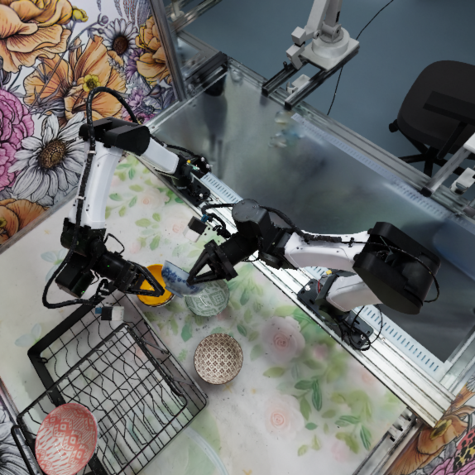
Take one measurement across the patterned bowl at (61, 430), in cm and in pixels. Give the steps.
Real size ≈ 12.1 cm
Edge pixels: (35, 439), (99, 439)
Size in the image = 99 − 35 = 64 px
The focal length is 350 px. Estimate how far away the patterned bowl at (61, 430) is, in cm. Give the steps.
Depth = focal length × real size ÷ size in the image = 350 × 12.1 ÷ 64 = 66.2 cm
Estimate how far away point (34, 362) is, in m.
0.877
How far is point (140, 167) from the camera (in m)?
1.190
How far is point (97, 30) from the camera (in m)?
0.954
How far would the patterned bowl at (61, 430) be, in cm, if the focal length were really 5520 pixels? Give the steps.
Depth = focal length × real size ÷ size in the image = 5520 × 12.1 ÷ 64 = 1043.6 cm
